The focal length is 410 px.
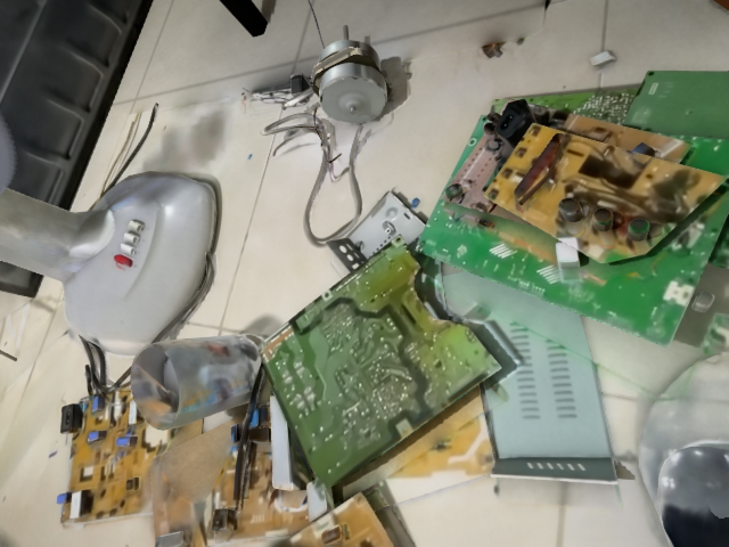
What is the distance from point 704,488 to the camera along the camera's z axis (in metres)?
0.284

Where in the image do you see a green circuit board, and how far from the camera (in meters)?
(357,342), 0.455 meters

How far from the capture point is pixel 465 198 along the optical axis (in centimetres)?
43.1

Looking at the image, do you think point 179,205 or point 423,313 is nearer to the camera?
point 423,313

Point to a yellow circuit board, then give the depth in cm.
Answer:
(563, 193), 35.9 cm

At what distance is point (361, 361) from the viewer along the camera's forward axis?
446 mm

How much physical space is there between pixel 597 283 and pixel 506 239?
3.56 inches

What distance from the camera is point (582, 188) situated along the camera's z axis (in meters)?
0.352

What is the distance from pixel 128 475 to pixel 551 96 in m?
0.752

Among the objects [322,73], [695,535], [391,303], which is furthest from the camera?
[322,73]

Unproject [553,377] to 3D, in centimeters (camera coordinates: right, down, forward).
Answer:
(17.8, 9.8, 38.9)

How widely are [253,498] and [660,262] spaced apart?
0.490 meters

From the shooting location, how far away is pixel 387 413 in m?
0.419

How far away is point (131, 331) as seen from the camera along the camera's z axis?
0.652m

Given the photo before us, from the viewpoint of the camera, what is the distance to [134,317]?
0.647 m

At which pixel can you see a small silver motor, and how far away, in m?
(341, 92), 0.538 m

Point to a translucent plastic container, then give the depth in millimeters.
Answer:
(183,376), 444 millimeters

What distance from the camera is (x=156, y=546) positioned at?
518 mm

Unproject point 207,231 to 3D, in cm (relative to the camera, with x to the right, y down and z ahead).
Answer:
(-25.5, -6.8, 66.9)

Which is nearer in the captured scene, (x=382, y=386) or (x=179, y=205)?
(x=382, y=386)

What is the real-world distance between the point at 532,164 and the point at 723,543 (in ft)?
1.013
